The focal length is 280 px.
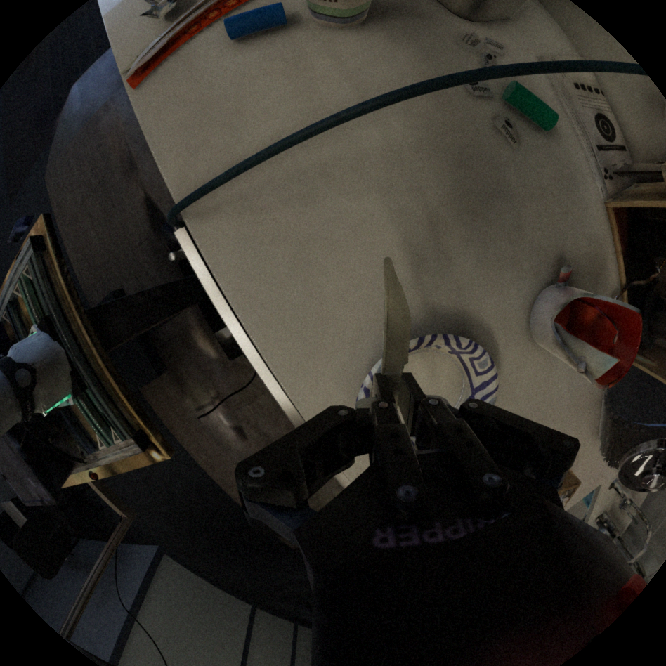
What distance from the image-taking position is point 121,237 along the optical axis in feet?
3.381

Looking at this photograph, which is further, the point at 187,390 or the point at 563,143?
the point at 187,390

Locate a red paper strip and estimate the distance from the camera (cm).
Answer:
(137,77), 16.9 cm

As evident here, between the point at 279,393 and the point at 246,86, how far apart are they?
1.174 ft

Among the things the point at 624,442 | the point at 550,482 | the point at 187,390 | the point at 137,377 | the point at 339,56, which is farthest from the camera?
the point at 187,390

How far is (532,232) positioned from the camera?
9.21 inches

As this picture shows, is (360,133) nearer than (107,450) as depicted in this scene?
Yes

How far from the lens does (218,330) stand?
3.530 ft

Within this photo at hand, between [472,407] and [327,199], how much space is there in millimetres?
204

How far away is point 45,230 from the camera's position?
1.085ft

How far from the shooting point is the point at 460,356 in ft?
0.864

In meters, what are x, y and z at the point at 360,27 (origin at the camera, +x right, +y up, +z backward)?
(0.030, 0.317, -0.165)

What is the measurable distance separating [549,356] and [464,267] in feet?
0.567

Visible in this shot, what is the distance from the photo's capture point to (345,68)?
7.31 inches

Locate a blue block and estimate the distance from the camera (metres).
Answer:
[254,21], 0.143 metres

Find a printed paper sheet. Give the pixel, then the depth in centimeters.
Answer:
(594, 155), 19.3 centimeters

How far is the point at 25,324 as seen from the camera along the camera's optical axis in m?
0.383

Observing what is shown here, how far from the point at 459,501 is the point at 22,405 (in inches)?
22.96

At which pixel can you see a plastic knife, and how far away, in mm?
(399, 325), 152 mm

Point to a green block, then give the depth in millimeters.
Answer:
[540,116], 171 millimeters

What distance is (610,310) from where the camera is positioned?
18.9 cm

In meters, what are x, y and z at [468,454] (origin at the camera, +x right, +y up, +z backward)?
(0.043, -0.038, -0.076)
